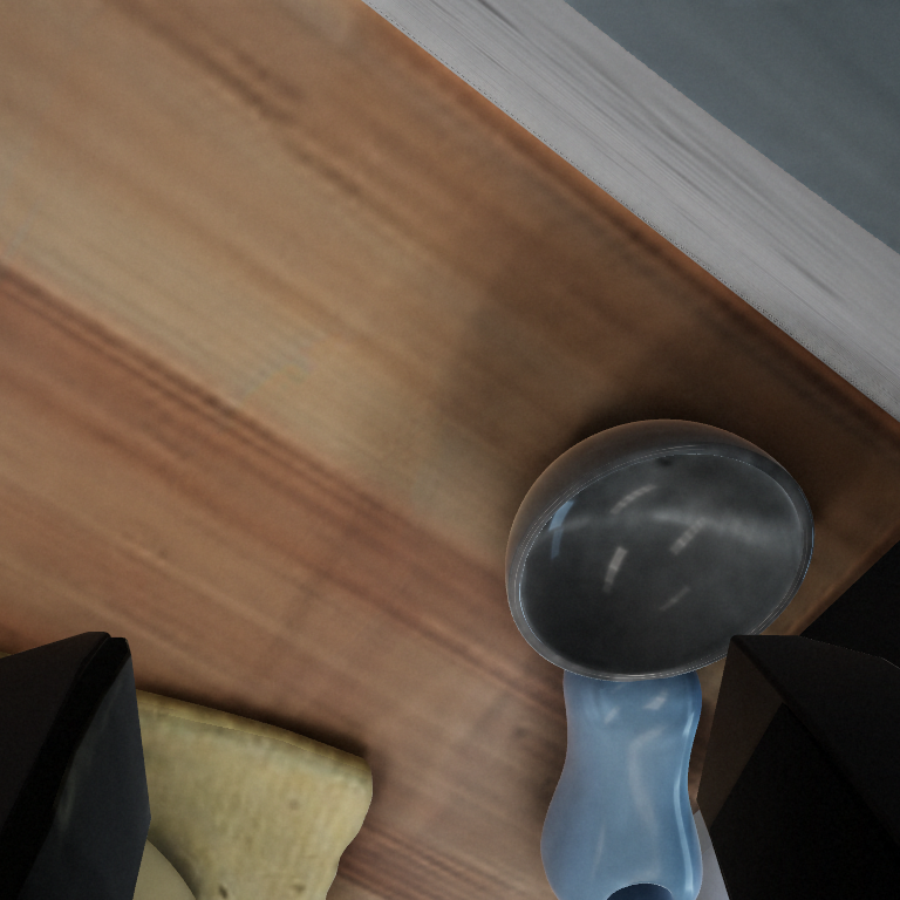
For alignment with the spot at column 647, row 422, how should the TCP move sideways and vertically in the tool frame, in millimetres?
27 millimetres right, 15 millimetres up.
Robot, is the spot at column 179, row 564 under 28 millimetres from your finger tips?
No.
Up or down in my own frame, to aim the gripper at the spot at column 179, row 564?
Down.
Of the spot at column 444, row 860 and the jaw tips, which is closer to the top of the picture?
The jaw tips.
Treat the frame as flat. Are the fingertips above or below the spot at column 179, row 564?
Below.
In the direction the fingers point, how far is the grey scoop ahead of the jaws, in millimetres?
41 millimetres.
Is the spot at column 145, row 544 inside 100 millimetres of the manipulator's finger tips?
Yes.
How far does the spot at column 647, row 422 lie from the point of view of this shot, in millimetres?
113 millimetres.
